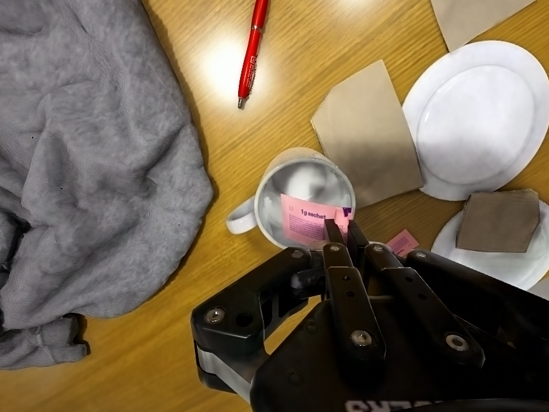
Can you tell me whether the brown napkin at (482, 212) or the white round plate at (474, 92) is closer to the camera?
The closer one is the white round plate.

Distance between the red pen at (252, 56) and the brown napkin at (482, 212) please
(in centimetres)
I get 35.6 cm.

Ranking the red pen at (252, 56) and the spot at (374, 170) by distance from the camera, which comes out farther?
The spot at (374, 170) is further.

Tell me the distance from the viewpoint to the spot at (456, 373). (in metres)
That's 0.061 m.

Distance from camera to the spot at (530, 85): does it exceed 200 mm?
yes

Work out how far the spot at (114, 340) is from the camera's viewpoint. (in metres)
Looks like 0.450 m.

